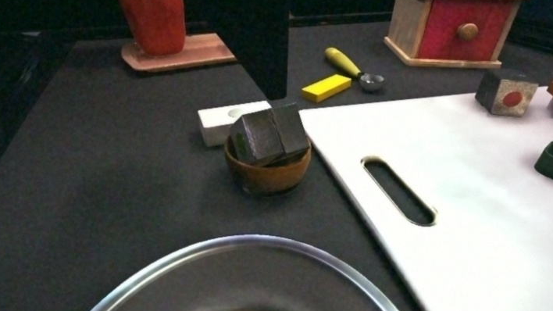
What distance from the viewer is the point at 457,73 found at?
45.9 cm

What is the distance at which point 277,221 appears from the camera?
0.687 ft

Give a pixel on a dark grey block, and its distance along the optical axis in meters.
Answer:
(261,134), 0.207 meters

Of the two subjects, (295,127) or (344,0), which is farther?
(344,0)

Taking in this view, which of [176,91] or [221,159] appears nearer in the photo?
[221,159]

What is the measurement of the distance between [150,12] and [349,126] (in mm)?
331

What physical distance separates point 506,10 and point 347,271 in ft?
1.653

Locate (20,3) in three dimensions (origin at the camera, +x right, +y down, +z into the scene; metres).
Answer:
(-0.430, -0.255, 0.519)

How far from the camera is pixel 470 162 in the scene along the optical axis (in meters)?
0.259

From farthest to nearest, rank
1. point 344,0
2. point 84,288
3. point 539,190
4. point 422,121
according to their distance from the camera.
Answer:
point 344,0 → point 422,121 → point 539,190 → point 84,288

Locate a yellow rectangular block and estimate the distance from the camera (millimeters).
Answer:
(337, 80), 396 millimeters

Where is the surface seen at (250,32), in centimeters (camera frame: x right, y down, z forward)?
(-1.3, -6.0, 15.0)

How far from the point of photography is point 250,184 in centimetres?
22.0

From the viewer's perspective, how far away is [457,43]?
0.465 m

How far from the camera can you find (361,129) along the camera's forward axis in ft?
0.990

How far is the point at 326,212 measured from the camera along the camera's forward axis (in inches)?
8.56

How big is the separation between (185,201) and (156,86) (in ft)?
0.750

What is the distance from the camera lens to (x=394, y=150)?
27.2 centimetres

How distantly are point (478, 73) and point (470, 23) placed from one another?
0.075 meters
